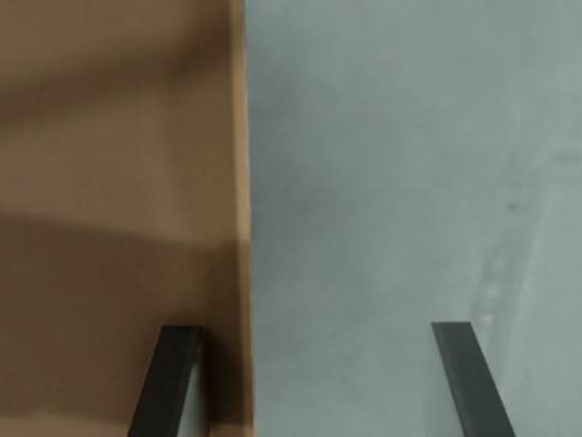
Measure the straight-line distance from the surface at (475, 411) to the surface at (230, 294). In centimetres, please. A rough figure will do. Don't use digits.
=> Four centimetres.
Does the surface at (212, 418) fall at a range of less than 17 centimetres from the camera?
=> Yep.
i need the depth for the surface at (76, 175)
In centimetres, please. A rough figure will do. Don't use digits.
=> Twelve centimetres.
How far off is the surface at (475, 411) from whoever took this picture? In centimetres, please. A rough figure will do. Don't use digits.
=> Ten centimetres.
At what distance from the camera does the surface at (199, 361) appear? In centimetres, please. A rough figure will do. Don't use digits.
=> Twelve centimetres.
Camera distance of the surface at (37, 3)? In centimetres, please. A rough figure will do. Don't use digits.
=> Eleven centimetres.
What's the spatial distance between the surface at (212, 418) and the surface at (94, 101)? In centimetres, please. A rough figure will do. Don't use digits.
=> Six centimetres.
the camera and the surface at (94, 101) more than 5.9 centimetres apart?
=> Yep.
